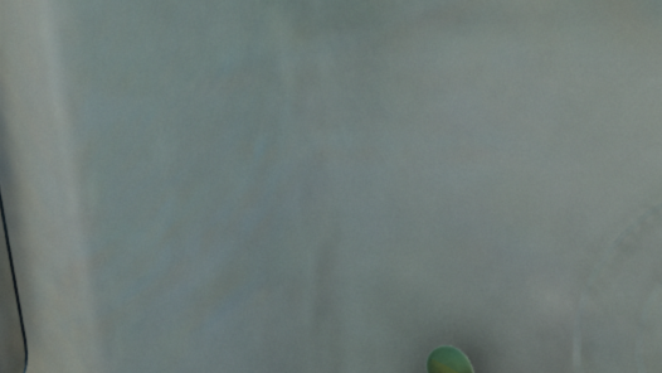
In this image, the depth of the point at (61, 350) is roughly 13 centimetres.
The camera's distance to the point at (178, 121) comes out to 14 centimetres.
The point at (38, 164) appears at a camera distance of 13 centimetres.
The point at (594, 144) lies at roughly 15 centimetres from the camera.
